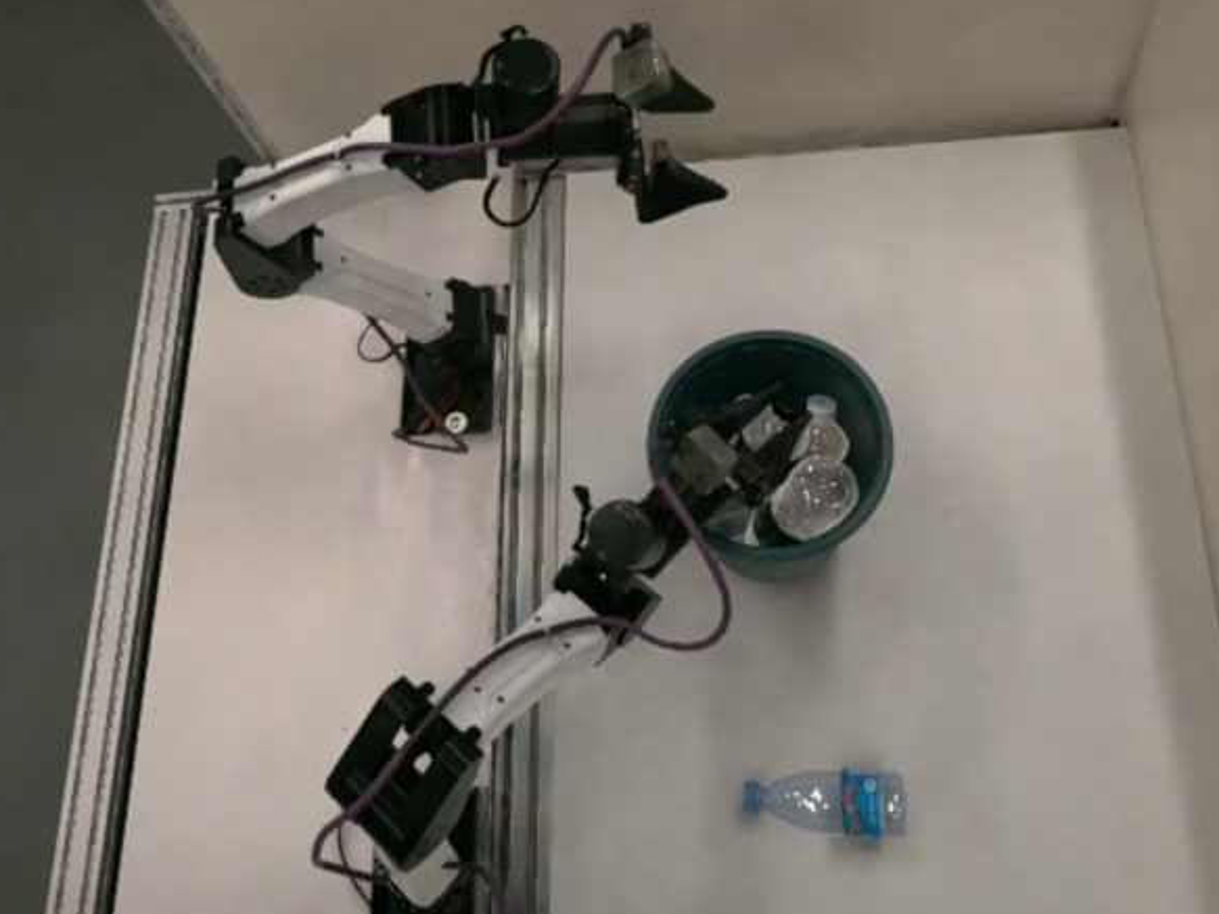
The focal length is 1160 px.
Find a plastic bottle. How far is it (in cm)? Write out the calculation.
Location: (826, 808)
Edges: (753, 803), (907, 803)
Size in pixels = 907 - 753 = 154 px
Real size ≈ 15.2 cm
Distance from the camera = focal length × real size / size in pixels = 1160 × 15.2 / 154 = 114.5 cm
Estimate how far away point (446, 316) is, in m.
1.303
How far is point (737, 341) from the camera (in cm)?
114.7
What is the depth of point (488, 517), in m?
1.388
